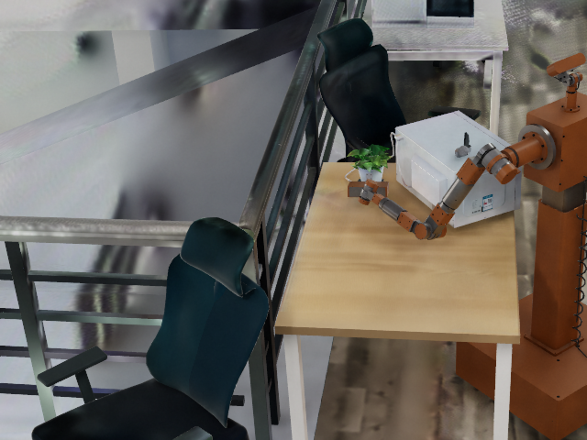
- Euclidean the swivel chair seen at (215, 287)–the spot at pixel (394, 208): 0.77 meters
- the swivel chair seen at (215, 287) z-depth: 3.62 meters
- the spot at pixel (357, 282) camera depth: 3.82 meters
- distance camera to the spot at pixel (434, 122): 4.33 meters
